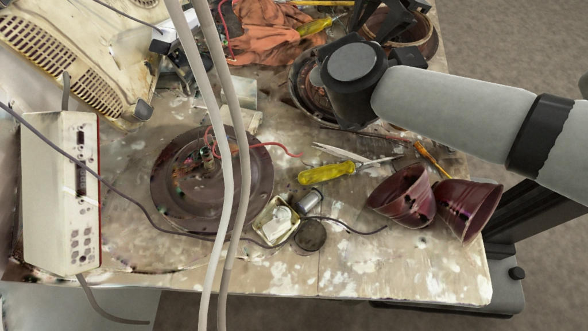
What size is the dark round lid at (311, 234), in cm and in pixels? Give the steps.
Actual size ≈ 5.3 cm
Edges: (303, 250), (319, 221)
Apparent size = √((319 − 303)² + (250 − 221)²) = 33 px
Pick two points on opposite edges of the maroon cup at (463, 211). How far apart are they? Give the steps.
Actual size ≈ 9.6 cm
Edges: (460, 241), (468, 180)
Apparent size = √((468 − 460)² + (241 − 180)²) = 62 px
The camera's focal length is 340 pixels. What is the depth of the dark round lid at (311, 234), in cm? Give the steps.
Distance from the camera = focal length × actual size ÷ apparent size = 340 × 5.3 ÷ 33 = 54.6 cm
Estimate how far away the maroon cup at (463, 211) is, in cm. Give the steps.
Distance from the camera = focal length × actual size ÷ apparent size = 340 × 9.6 ÷ 62 = 52.6 cm
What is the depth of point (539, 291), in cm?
130.3
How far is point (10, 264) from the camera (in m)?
0.503
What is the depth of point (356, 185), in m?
0.600
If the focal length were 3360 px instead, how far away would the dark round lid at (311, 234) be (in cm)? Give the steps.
Distance from the camera = focal length × actual size ÷ apparent size = 3360 × 5.3 ÷ 33 = 539.6 cm
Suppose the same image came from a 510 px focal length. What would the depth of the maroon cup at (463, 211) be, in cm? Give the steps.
Distance from the camera = focal length × actual size ÷ apparent size = 510 × 9.6 ÷ 62 = 79.0 cm
